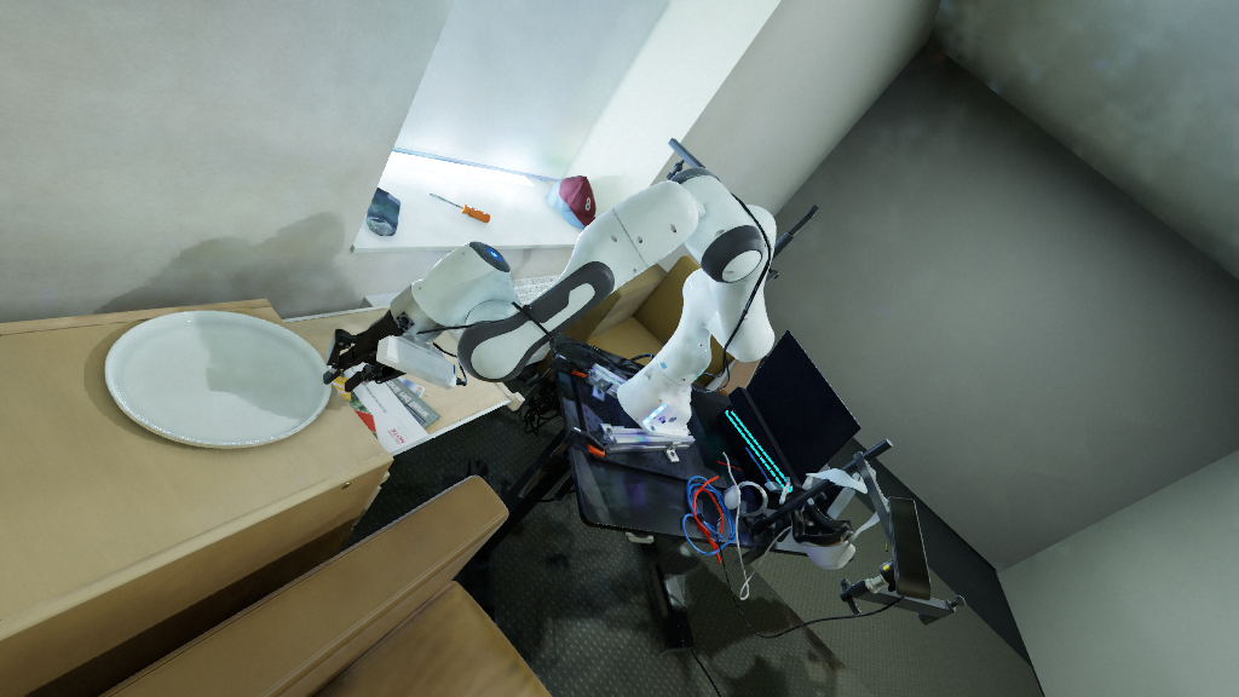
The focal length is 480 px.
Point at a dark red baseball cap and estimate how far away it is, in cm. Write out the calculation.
Location: (570, 189)
Edges: (566, 178), (595, 214)
Span in the image = √((595 − 566)² + (214 − 178)²) = 46 px
Physical span ≈ 18.7 cm
Depth = focal length × physical span / span in the image = 480 × 18.7 / 46 = 195.1 cm
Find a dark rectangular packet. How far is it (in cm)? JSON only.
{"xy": [424, 416], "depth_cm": 94.8}
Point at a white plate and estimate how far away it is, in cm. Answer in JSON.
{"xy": [172, 368], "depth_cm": 69.2}
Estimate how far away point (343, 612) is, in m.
0.64
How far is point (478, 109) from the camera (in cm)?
155.4
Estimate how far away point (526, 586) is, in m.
1.61
